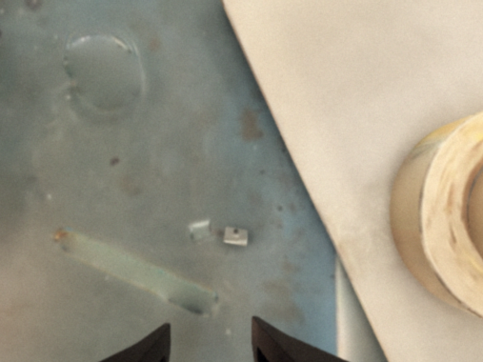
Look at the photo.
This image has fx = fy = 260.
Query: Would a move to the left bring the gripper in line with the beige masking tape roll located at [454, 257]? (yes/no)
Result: no
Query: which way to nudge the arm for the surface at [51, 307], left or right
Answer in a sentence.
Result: From the hand's current position, the surface at [51, 307] is to the left.
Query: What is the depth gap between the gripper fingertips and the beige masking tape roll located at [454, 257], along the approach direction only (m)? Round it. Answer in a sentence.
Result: Moving straight along its axis, the tool tip reaches the level of the beige masking tape roll located at [454, 257] after 0.02 meters.
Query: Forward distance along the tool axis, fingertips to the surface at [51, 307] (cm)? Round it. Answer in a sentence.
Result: The remaining forward travel before the fingers are even with the surface at [51, 307] is 6 centimeters.
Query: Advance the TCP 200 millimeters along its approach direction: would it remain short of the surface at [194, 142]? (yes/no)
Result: no
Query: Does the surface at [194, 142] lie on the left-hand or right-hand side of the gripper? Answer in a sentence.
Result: To center on the surface at [194, 142], the arm must translate left.
